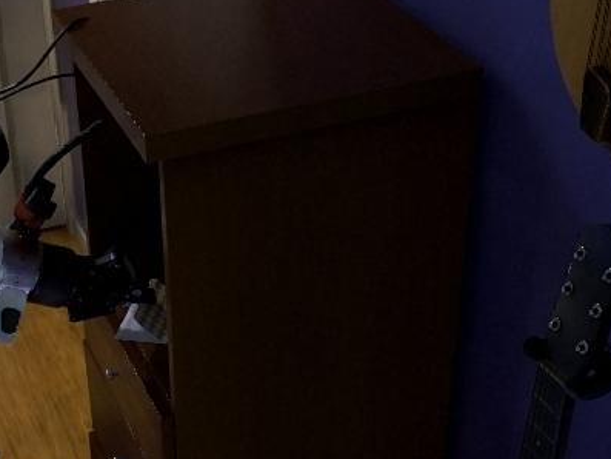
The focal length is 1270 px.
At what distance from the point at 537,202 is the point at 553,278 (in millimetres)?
87

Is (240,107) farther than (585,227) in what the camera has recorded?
Yes

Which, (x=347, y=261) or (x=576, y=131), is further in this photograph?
(x=347, y=261)

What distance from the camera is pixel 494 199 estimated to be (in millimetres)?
1526

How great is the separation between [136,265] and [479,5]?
620mm

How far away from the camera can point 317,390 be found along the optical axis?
1594 mm

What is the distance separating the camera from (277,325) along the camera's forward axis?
1.51 metres

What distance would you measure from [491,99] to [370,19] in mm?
190

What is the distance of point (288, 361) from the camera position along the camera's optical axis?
60.91 inches

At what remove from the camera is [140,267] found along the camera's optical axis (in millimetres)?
1772

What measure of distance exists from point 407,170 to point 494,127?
0.380 feet

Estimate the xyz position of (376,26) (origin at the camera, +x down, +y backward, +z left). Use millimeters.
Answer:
(-245, -1539, -86)

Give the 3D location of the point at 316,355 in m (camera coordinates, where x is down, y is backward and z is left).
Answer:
(0.155, -1.562, -0.013)

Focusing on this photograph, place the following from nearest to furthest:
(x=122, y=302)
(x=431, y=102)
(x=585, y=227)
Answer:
(x=585, y=227) → (x=431, y=102) → (x=122, y=302)

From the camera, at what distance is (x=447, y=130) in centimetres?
147.0

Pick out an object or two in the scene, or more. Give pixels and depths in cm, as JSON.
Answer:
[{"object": "acoustic guitar", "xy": [602, 248], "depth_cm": 116.2}, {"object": "cabinet top drawer", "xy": [148, 407], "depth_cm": 156.2}]

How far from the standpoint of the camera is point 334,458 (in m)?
1.67

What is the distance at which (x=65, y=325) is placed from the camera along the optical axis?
3.48 metres
